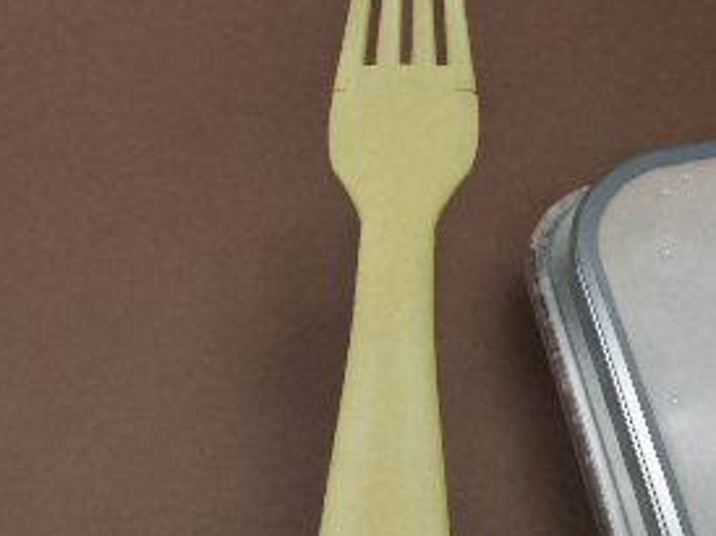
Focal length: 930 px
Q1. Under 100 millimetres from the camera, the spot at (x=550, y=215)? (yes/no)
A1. No

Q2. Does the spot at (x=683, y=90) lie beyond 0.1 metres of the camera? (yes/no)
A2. Yes

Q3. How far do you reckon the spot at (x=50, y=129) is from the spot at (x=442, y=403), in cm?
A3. Approximately 12.7 centimetres

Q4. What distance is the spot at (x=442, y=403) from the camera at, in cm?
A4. Approximately 19.8 centimetres

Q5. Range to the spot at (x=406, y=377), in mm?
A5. Approximately 131 millimetres

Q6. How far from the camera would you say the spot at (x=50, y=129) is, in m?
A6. Approximately 0.247 metres

